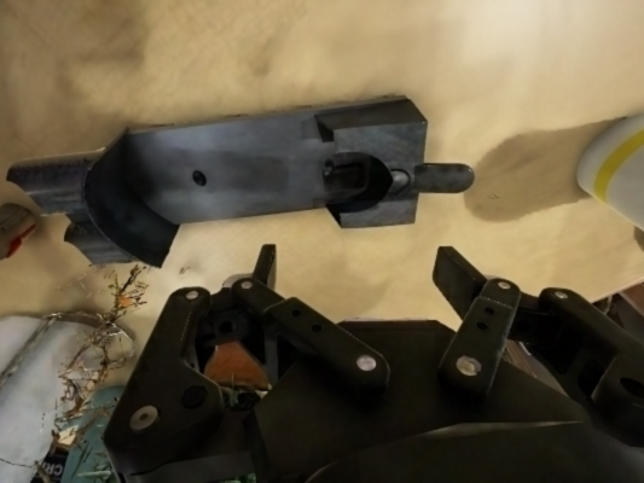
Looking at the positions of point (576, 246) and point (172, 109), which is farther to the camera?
point (576, 246)

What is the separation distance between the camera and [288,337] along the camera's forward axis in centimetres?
8.8

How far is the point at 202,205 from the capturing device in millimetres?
295

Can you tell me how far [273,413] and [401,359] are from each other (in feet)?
0.124

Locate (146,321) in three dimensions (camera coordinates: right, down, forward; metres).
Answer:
(-0.242, 0.111, 0.415)

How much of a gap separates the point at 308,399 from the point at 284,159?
0.224 m

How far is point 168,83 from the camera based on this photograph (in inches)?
9.31

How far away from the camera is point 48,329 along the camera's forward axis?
384mm

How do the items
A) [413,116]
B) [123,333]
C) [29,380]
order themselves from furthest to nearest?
[123,333]
[29,380]
[413,116]

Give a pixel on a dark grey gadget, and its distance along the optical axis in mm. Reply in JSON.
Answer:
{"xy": [168, 172], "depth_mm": 269}

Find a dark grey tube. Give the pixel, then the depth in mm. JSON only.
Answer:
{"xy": [7, 219], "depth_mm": 279}

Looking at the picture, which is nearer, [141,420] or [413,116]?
[141,420]

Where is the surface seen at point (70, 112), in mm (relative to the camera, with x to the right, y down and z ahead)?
(-207, -106, 246)

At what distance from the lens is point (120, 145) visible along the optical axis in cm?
24.6

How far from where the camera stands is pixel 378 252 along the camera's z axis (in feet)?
1.169

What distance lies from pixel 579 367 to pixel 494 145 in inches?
9.24

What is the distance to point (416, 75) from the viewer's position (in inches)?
9.53

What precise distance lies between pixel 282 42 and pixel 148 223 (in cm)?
19.7

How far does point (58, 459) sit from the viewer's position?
126.4 cm
